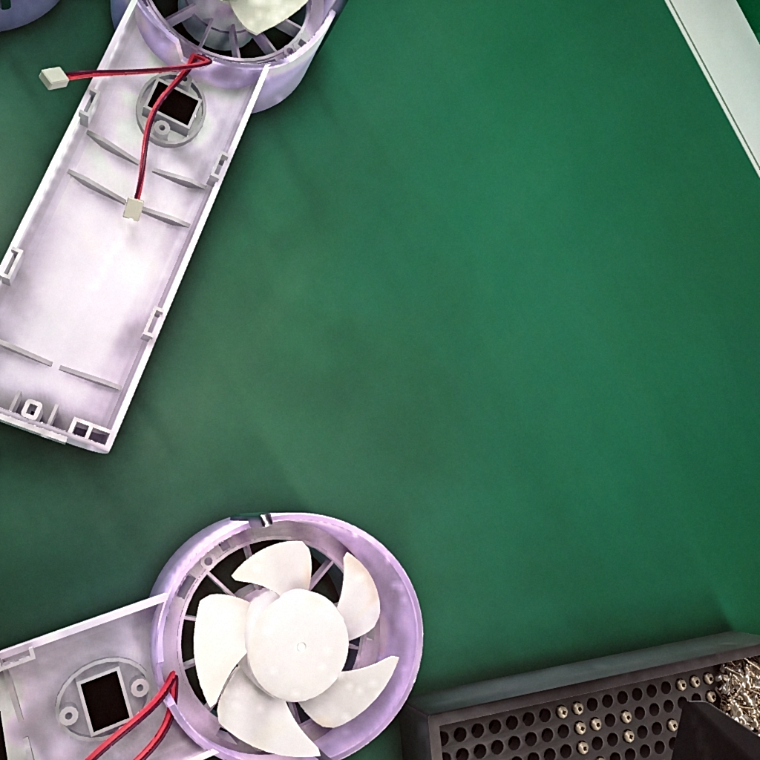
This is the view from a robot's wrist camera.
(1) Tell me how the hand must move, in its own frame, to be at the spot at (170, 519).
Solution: 0.054 metres to the left / 0.036 metres down / 0.118 metres forward
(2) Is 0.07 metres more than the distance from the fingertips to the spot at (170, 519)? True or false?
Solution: false
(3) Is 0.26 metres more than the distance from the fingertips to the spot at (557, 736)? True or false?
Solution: true
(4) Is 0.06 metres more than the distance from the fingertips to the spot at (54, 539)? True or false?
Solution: false
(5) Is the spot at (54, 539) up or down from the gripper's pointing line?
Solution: down
